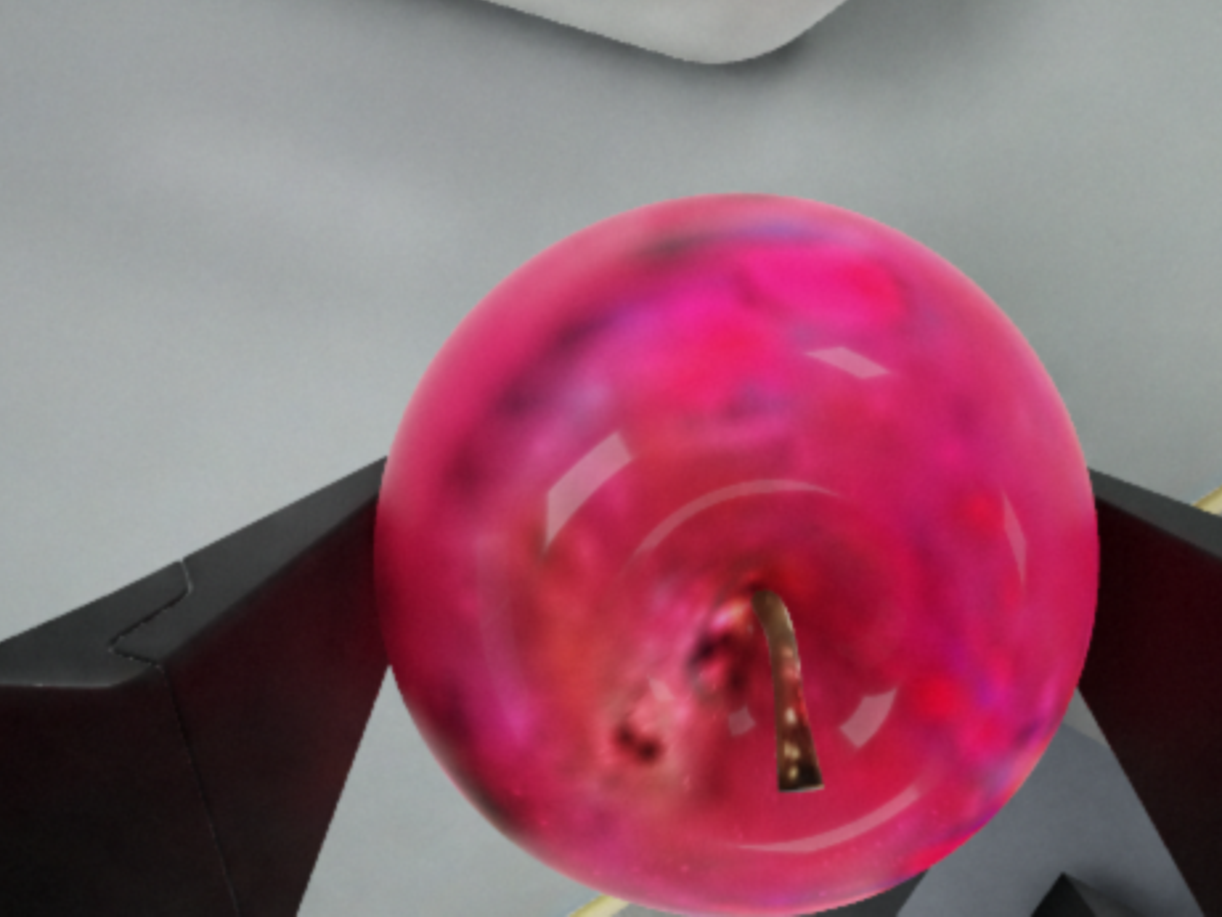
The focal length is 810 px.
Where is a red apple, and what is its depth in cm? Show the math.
Position in the image: (825, 658)
Endpoints: (373, 555), (1097, 555)
Size in the image = 1097 - 373 = 724 px
Real size ≈ 6.8 cm
Depth = focal length · real size / size in the image = 810 · 6.8 / 724 = 7.6 cm
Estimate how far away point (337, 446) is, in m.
0.207
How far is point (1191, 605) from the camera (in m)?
0.077
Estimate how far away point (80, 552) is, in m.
0.206
